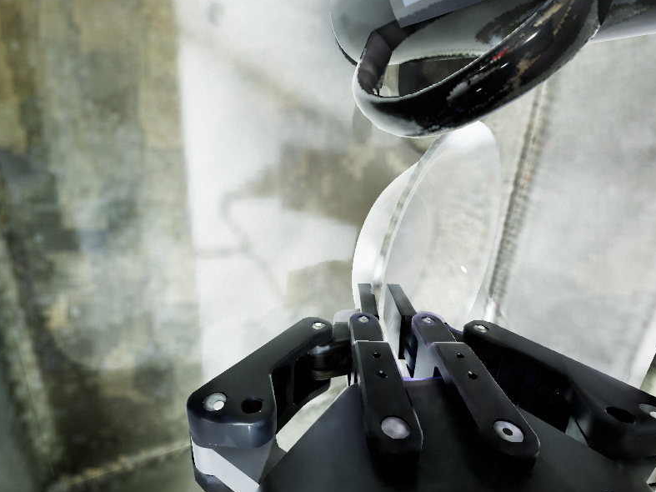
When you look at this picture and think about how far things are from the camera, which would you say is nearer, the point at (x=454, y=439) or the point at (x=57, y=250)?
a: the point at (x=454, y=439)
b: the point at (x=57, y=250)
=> a
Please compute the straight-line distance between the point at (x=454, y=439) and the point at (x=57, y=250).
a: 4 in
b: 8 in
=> b
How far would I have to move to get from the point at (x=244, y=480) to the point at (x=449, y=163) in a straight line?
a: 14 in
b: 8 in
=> b
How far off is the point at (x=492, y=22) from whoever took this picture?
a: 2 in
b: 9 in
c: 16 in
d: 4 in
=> d
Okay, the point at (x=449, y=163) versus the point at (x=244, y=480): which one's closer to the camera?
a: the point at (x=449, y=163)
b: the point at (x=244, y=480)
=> b
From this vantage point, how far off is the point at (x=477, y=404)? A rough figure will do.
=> 3 in
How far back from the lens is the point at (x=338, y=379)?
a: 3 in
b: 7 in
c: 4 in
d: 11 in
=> d
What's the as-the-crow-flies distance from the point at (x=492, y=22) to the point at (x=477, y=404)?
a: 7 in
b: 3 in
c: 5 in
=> c
